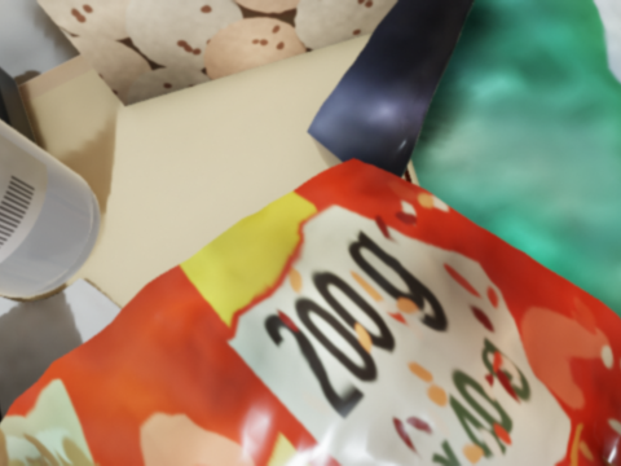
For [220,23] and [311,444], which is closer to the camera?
[311,444]

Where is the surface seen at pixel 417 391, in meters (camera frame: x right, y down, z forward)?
(0.030, 0.045, 0.118)

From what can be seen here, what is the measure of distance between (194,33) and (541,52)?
0.545 feet

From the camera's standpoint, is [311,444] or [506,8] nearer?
[311,444]

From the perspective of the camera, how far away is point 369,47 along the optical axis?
174mm

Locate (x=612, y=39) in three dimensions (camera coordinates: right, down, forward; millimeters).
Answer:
(106, -68, 152)

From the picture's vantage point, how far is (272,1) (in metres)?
0.210

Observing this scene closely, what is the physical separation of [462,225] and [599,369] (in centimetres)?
5.4

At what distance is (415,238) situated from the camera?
0.135 m

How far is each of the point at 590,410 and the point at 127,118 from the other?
0.869 feet

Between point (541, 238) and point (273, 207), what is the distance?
9.1 cm

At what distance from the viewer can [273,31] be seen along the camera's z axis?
22.7cm

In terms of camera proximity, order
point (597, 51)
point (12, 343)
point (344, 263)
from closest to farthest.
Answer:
1. point (344, 263)
2. point (597, 51)
3. point (12, 343)

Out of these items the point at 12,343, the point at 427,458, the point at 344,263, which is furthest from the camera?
the point at 12,343

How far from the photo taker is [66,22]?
0.198m

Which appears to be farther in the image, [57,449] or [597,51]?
[597,51]

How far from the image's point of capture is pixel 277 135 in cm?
22.9

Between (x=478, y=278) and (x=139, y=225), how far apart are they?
6.93 inches

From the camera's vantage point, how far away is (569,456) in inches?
4.50

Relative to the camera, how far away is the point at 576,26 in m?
0.156

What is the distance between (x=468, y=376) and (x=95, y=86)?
0.278m

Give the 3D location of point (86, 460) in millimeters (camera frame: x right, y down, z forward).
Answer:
(-71, 72, 121)

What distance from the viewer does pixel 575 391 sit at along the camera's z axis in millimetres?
120
